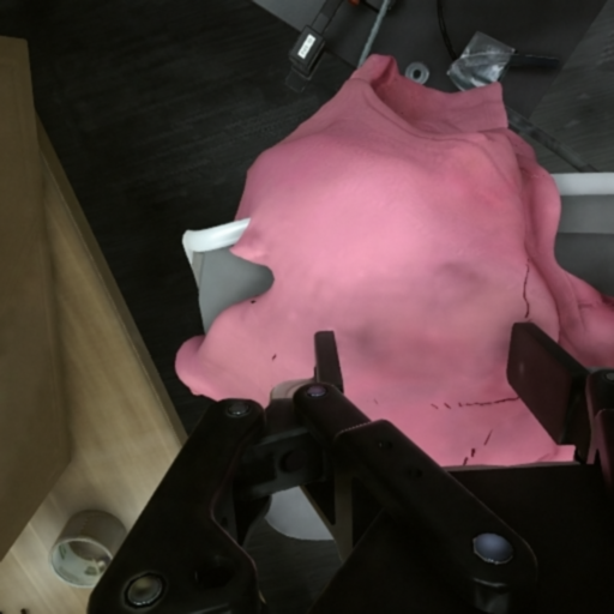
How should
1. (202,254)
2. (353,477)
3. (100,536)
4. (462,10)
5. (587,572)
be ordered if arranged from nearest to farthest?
(587,572) < (353,477) < (202,254) < (462,10) < (100,536)

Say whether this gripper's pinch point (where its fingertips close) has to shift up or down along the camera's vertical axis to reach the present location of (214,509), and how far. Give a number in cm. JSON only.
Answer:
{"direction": "down", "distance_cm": 2.2}

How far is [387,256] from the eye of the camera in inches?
7.07

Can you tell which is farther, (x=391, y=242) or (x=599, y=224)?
(x=599, y=224)

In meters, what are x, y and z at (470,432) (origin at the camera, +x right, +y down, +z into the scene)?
(0.064, 0.049, 0.201)

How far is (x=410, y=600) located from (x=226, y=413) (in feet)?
0.186

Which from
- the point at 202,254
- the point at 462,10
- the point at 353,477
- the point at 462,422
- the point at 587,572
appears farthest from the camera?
the point at 462,10

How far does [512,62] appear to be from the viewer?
1.416 feet

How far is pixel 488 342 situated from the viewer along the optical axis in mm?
170

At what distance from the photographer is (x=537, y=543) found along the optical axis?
0.264 feet

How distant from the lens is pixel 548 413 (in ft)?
0.469

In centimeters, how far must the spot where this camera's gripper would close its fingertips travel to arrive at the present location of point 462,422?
4.6

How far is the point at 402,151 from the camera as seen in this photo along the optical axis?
0.624 feet

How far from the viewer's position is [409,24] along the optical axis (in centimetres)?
43.2

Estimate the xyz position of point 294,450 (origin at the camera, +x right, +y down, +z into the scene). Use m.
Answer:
(-0.003, 0.033, 0.119)

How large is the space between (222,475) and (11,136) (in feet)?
1.584

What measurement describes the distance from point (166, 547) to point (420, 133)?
6.70 inches

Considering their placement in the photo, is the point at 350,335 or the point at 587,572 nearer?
the point at 587,572

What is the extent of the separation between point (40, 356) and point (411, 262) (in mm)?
488

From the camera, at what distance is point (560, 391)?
0.446ft

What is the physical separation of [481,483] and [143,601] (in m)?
0.060

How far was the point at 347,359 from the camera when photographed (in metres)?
0.190

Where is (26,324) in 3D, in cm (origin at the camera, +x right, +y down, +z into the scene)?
(-27.8, 1.7, 51.3)

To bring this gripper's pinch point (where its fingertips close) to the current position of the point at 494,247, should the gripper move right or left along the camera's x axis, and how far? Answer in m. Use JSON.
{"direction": "right", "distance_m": 0.027}

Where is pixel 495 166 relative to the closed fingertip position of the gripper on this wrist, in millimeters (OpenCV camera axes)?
(28, -63, 7)

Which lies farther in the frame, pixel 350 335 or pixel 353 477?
pixel 350 335
